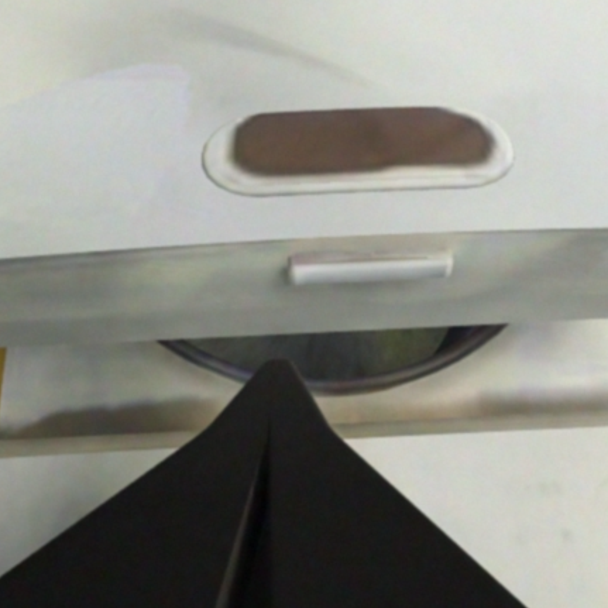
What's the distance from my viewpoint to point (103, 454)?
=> Approximately 17.1 cm.
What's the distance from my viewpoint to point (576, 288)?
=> Approximately 12.7 cm.
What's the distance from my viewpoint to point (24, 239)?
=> Approximately 10.6 cm.
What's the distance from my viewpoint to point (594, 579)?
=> Approximately 16.4 cm.
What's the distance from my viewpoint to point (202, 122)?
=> Approximately 12.3 cm.
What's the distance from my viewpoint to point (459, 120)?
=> Approximately 12.0 cm.
